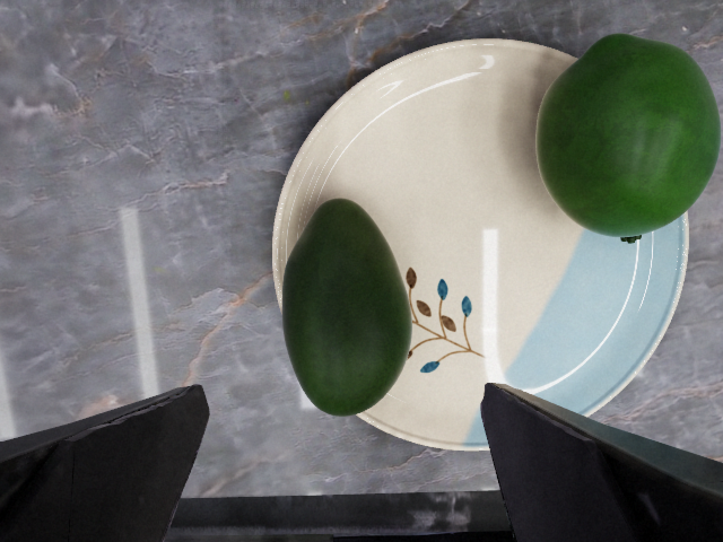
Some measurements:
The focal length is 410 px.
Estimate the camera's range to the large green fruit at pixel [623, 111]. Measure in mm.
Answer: 147mm.
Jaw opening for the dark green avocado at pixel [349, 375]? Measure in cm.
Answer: 5.6cm.
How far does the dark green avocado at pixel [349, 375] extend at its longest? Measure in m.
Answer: 0.088m.
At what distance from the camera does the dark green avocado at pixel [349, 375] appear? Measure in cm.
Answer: 16.2cm.
